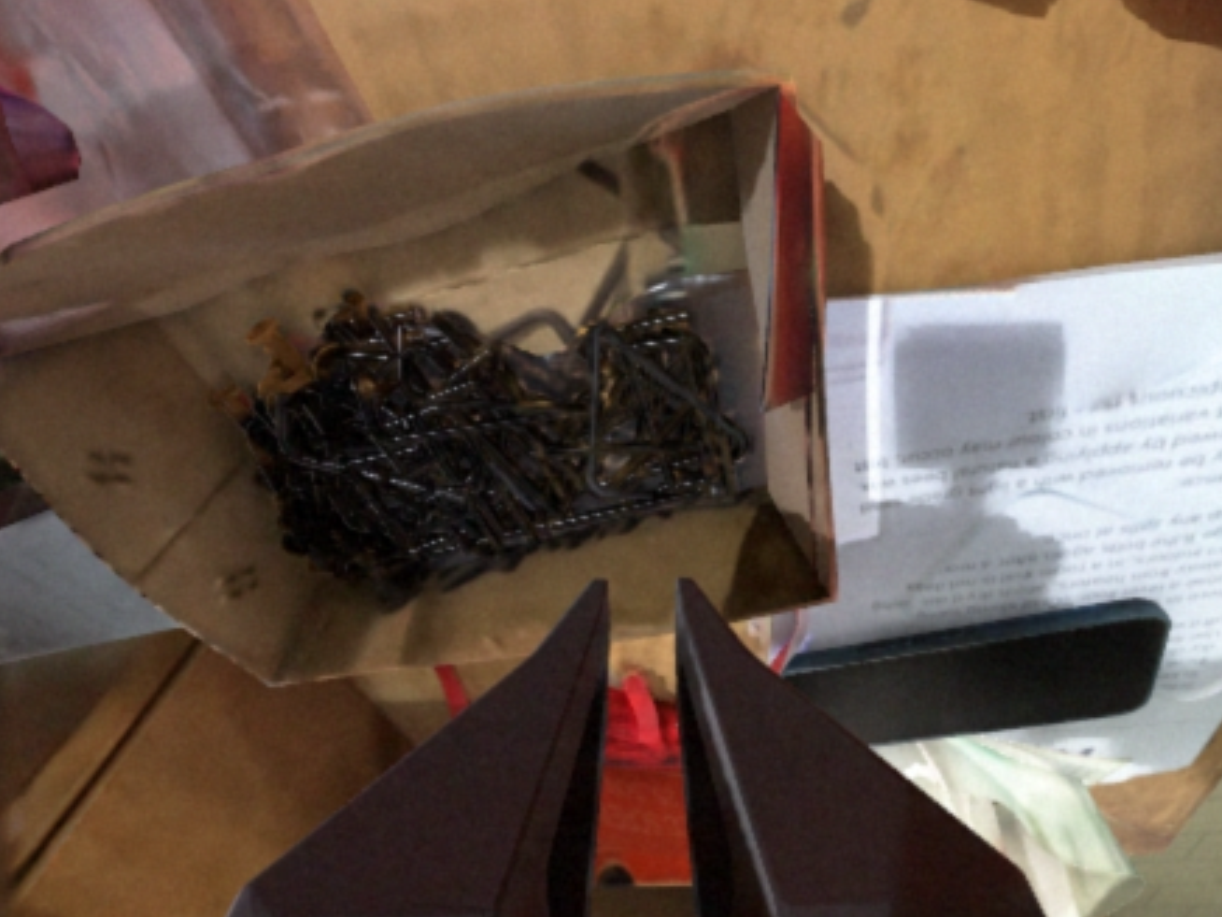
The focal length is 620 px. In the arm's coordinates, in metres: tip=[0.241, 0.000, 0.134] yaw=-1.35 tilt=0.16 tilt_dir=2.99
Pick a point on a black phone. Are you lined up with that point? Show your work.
Black phone: pixel (875, 677)
Where the gripper would land: (661, 357)
Offset right in the picture ≈ 0.103 m
Offset up in the picture ≈ -0.155 m
Picture right, in the arm's axes = (cos(yaw), sin(yaw)) = (cos(-1.35), sin(-1.35)) = (0.219, -0.976)
Picture up, in the arm's axes = (-sin(yaw), cos(yaw)) = (0.976, 0.219)
Move = offset right × picture right + offset up × picture up = 0.103 × (0.219, -0.976) + (-0.155) × (0.976, 0.219) = (-0.129, -0.134) m
Goal = tip + move = (0.241, 0.000) + (-0.129, -0.134) = (0.112, -0.134) m
Distance to move = √((-0.129)² + (-0.134)²) = 0.186 m
Lined up (within 0.02 m)? 0.186 ≥ 0.02, so no
